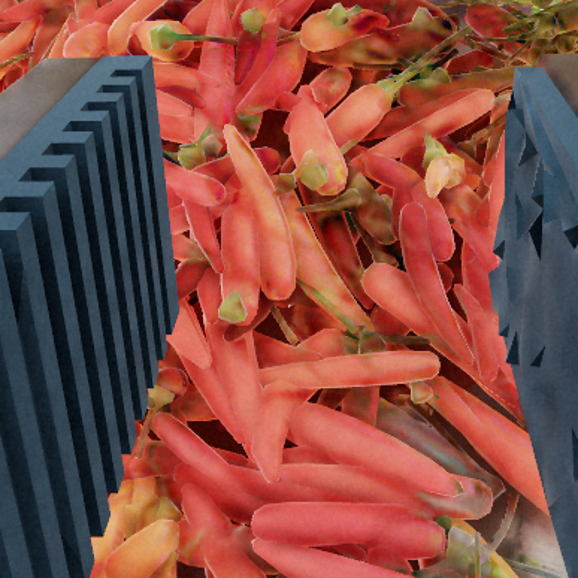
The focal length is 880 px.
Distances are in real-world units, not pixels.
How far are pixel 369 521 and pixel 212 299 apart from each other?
69mm

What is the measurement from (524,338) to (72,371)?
0.103 ft

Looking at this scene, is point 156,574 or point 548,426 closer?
point 548,426

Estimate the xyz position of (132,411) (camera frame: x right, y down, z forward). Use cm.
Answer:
(-1.1, 0.9, 6.5)

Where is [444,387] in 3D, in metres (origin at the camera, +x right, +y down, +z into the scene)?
(0.040, 0.025, 0.227)

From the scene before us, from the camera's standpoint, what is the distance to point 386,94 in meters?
0.26

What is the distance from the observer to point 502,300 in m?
0.07

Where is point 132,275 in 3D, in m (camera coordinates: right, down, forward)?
(-0.012, -0.001, 0.067)

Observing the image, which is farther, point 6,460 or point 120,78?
point 120,78

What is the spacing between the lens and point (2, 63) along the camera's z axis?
29.2 centimetres

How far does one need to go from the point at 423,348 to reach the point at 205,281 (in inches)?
2.53

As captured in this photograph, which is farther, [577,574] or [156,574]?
[156,574]

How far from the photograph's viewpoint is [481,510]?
0.21 m

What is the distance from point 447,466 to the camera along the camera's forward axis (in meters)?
0.22

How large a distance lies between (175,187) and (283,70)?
5.4 cm

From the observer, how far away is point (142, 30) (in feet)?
0.89

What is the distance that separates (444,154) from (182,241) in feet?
0.26

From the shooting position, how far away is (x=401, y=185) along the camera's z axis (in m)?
0.25

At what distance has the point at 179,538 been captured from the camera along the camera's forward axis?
0.21 meters

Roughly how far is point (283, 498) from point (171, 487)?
0.03 m

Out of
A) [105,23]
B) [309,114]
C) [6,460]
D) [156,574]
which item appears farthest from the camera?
[105,23]

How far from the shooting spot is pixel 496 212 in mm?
236

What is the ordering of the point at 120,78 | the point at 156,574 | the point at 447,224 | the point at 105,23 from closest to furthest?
the point at 120,78 < the point at 156,574 < the point at 447,224 < the point at 105,23
